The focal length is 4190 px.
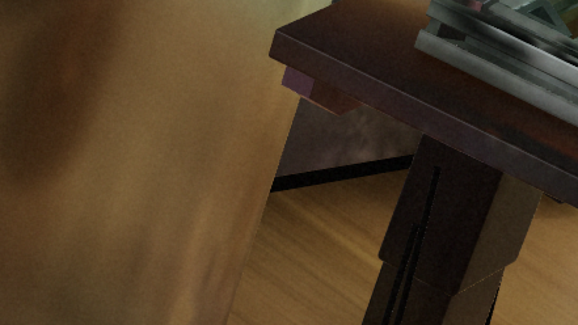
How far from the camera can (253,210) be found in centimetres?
352.7

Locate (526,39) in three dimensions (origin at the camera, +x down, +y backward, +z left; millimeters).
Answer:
(-73, -2483, -141)

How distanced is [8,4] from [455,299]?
1.676 ft

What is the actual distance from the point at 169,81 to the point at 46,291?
0.19m

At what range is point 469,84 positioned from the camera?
8.192 ft

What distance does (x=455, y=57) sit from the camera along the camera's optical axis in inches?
98.68

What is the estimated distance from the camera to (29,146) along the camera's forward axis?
127.56 inches

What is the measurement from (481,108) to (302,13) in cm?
97.6

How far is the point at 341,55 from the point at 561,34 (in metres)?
0.14

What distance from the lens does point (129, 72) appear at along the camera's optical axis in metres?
3.29

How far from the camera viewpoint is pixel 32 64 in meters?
3.19

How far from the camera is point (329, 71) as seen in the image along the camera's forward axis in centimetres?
248.2

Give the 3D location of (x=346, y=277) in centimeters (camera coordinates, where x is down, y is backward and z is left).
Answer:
(10.8, -393.8, -5.4)

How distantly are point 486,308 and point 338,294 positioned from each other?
1.03m

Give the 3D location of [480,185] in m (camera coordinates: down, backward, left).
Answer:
(0.015, -2.754, -0.126)

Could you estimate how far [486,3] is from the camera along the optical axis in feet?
8.22

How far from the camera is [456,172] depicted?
2760 millimetres
